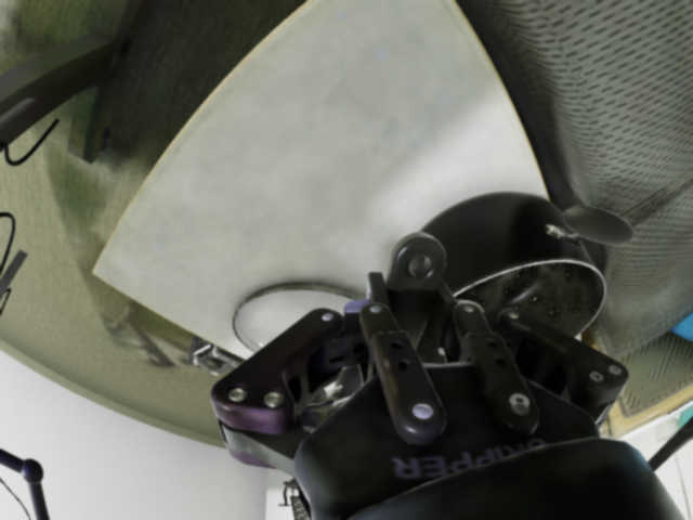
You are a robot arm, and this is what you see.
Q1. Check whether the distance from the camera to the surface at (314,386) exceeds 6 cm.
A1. Yes

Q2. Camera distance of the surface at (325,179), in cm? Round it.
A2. 30

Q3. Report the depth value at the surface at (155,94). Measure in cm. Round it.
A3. 61

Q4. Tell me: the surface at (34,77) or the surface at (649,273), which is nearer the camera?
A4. surface at (34,77)

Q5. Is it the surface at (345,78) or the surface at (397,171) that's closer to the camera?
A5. surface at (345,78)

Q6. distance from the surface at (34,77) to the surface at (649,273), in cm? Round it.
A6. 114

